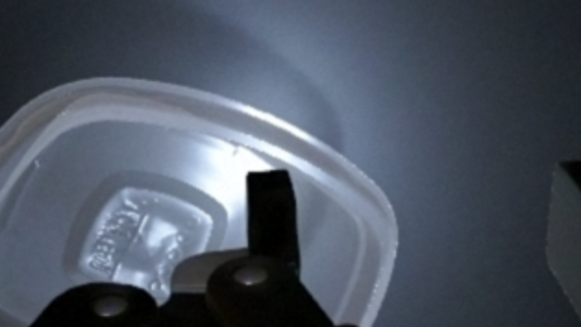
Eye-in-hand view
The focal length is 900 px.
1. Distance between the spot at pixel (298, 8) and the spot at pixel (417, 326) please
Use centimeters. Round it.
Roughly 18 cm
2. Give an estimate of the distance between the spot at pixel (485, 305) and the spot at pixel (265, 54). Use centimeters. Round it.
Roughly 19 cm
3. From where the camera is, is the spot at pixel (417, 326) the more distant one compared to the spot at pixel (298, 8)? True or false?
True
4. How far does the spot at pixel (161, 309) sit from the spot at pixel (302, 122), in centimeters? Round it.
Roughly 27 cm
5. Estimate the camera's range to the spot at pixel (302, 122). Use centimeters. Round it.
Roughly 39 cm
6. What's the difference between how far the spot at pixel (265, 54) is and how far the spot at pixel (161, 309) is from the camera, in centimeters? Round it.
Roughly 25 cm
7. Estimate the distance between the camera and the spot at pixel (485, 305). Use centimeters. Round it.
Roughly 46 cm
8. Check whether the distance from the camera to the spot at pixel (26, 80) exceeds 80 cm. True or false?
False
